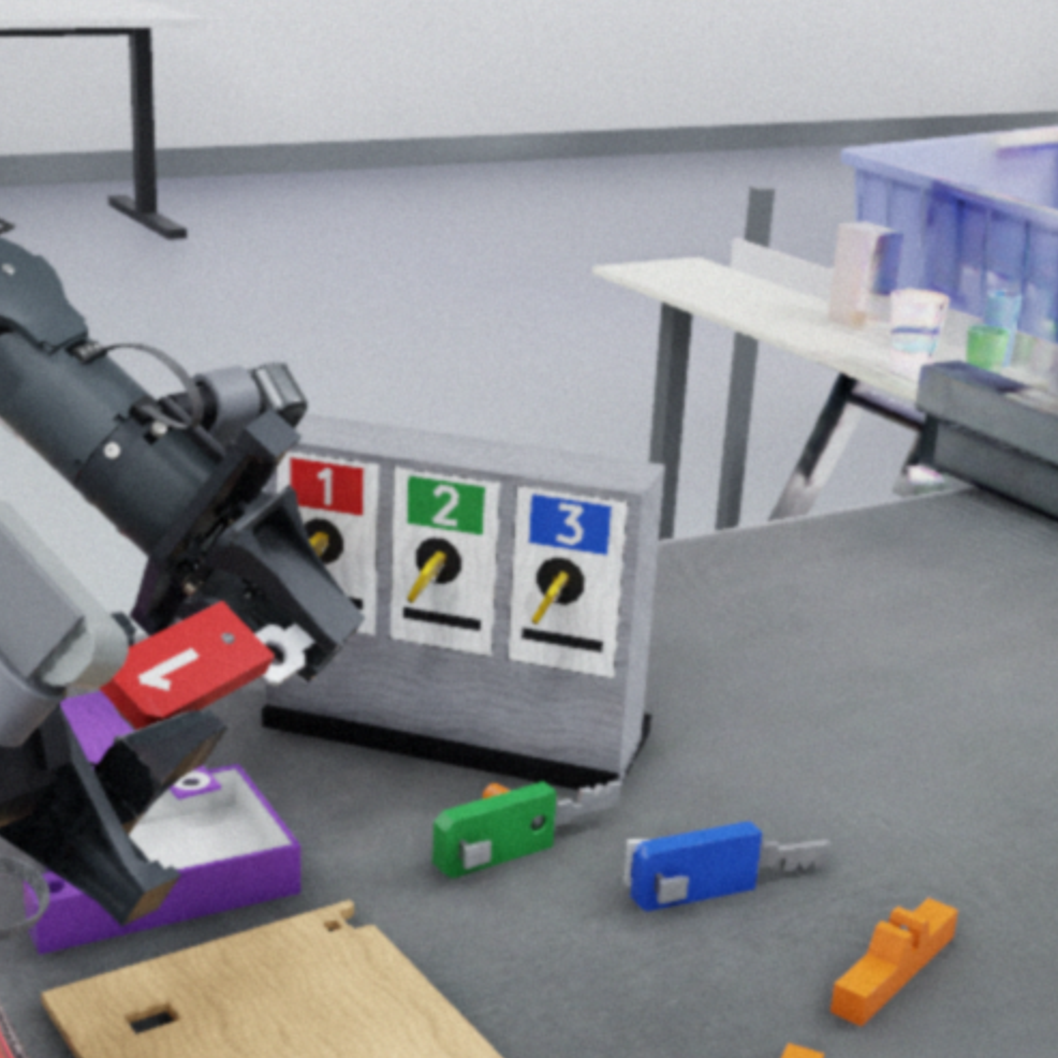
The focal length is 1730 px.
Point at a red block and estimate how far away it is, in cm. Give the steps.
Location: (157, 674)
Edges: (165, 630), (204, 705)
Span in pixels = sqrt((204 - 165)^2 + (705 - 630)^2) = 85 px
Real span ≈ 3.6 cm
Distance from the camera = focal length * real span / span in pixels = 1730 * 3.6 / 85 = 73.3 cm
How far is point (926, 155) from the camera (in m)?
2.25
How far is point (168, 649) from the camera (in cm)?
70.4
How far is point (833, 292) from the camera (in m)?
2.00
